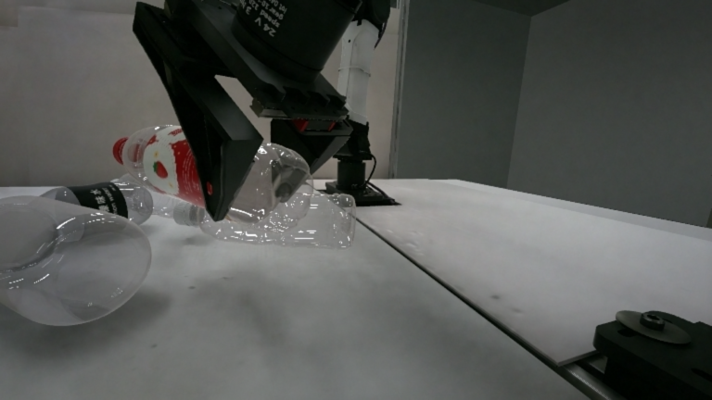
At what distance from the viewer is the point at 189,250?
0.316m

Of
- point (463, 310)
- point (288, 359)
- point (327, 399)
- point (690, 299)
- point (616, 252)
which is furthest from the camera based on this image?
point (616, 252)

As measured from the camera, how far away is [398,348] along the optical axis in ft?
0.584

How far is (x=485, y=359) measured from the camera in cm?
17.2

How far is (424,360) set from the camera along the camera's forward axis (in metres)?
0.169

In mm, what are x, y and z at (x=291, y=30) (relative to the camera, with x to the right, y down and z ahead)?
(-33, -88, 150)

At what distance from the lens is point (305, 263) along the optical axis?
29.6 cm

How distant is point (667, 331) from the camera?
0.163m

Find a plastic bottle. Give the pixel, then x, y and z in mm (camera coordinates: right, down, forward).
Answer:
(289, 193), at (-47, -5, 205)

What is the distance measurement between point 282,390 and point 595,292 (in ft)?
0.886

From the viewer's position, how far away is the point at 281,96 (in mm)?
151

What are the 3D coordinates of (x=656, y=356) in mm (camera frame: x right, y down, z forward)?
(152, 79, 146)

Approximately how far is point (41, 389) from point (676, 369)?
303 millimetres

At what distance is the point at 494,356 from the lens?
17.5 centimetres

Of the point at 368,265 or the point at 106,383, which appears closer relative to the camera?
the point at 106,383

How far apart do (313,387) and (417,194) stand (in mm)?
604

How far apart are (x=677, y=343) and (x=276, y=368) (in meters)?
0.213

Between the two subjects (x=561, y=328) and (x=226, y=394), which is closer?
(x=226, y=394)
